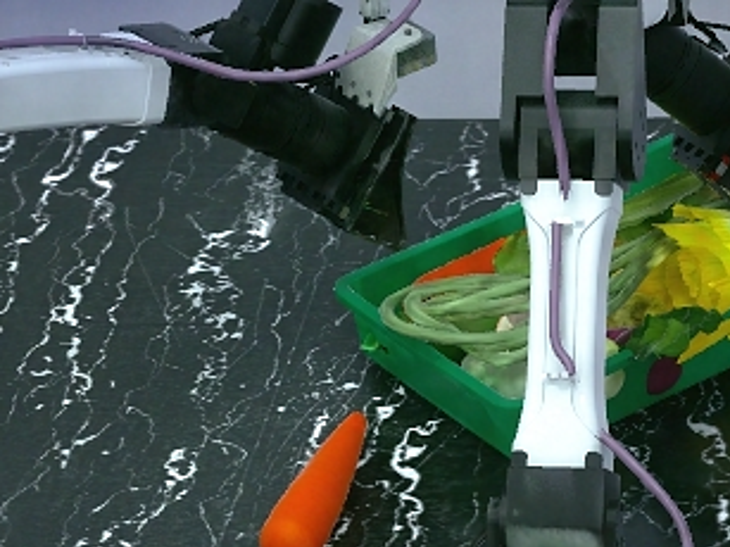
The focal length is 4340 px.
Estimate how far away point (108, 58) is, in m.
3.054
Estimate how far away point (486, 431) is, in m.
3.211
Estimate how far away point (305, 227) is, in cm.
351.8
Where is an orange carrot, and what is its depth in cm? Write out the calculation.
Position in the image: (334, 464)
Edges: (297, 478), (342, 504)
Size in the image = √((342 - 297)² + (504 - 478)²) = 52 px
Actual size ≈ 3.8 cm
Depth = focal length × actual size / size in the image = 4340 × 3.8 / 52 = 317.2 cm
